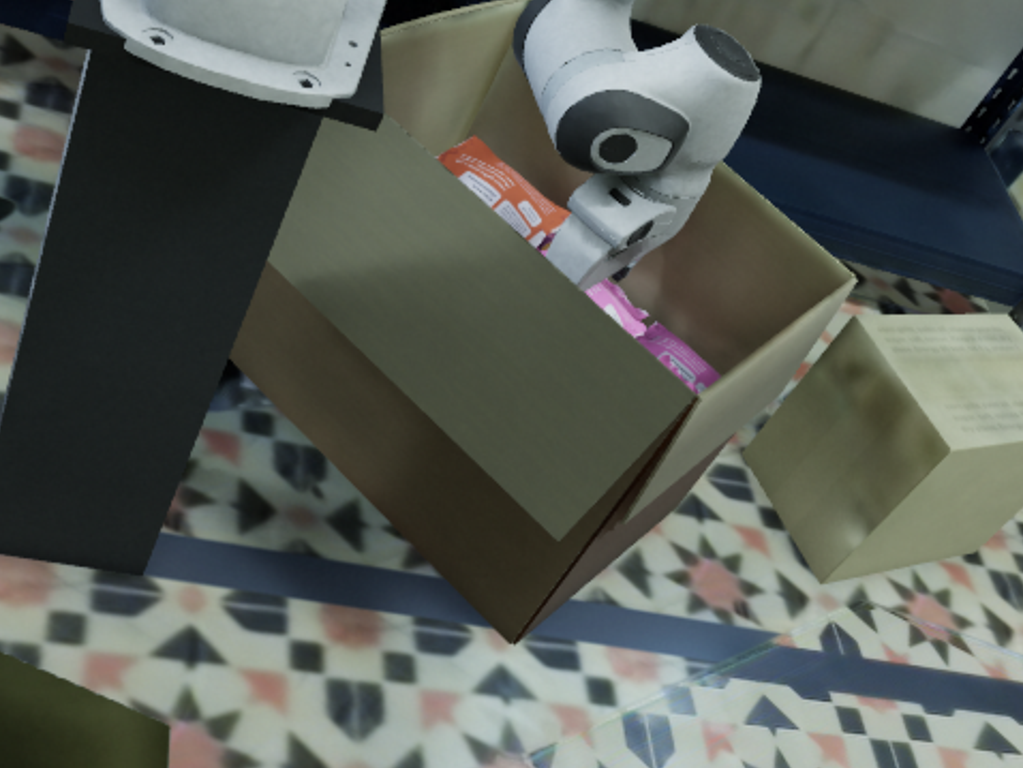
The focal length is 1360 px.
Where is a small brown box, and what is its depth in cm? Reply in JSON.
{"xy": [976, 435], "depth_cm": 139.1}
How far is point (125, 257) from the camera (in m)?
0.905
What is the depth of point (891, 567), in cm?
156.5
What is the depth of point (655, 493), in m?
1.162
